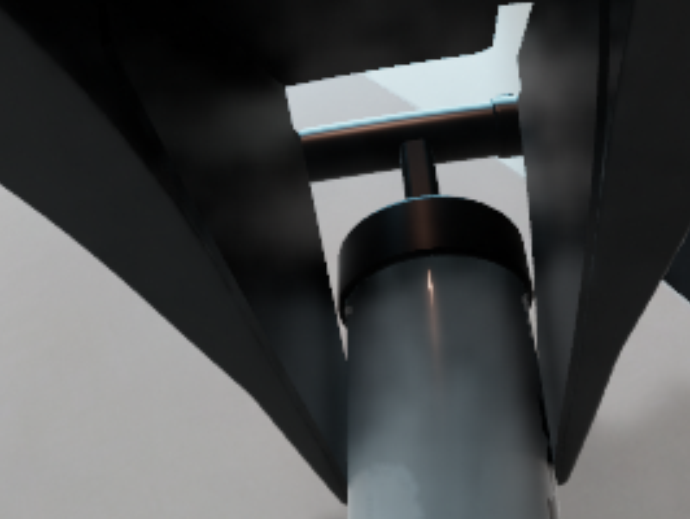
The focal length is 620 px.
* **estimated depth of the point at (577, 429) (cm):** 8.7
* **far object the point at (146, 445) vs the point at (22, 125):** point at (146, 445)
* **Euclidean the point at (577, 429)–the point at (22, 125) (cm):** 8.2
* **the point at (341, 32) to the point at (533, 458) dist (cm):** 7.1
